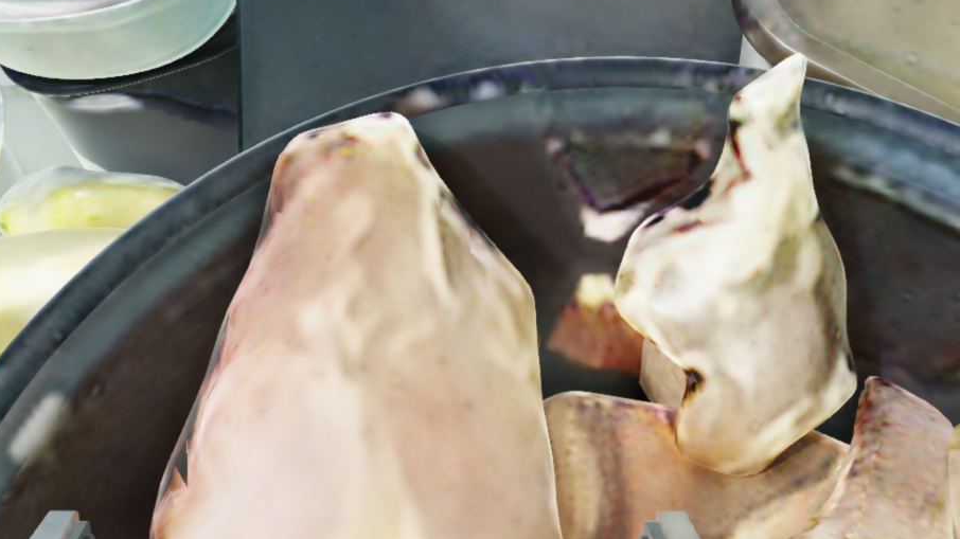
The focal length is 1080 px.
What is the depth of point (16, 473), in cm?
20.6
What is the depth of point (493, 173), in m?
0.252
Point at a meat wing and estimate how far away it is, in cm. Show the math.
Location: (772, 312)
Opposite edges: (614, 292), (838, 252)
Apparent size = √((838 − 614)² + (292 − 252)²) = 228 px
Physical size ≈ 4.7 cm
Distance from the camera = focal length × physical size / apparent size = 1080 × 4.7 / 228 = 22.3 cm
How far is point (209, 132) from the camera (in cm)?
105.1
